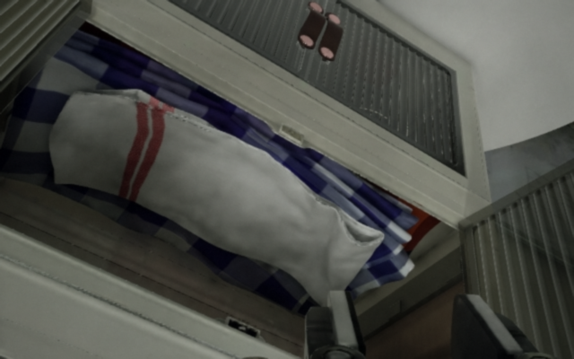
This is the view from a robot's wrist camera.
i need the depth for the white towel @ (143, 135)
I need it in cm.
About 50.9 cm
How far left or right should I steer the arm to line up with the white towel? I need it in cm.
16.8 cm to the left
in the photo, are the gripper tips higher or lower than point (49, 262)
Lower
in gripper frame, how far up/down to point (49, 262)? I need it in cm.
2.0 cm down
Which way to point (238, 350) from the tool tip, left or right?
Left
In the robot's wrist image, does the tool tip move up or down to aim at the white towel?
Up
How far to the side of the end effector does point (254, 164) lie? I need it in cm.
6.3 cm to the left
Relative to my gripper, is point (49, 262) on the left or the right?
Left
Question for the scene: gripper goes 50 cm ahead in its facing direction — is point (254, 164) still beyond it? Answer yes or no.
No
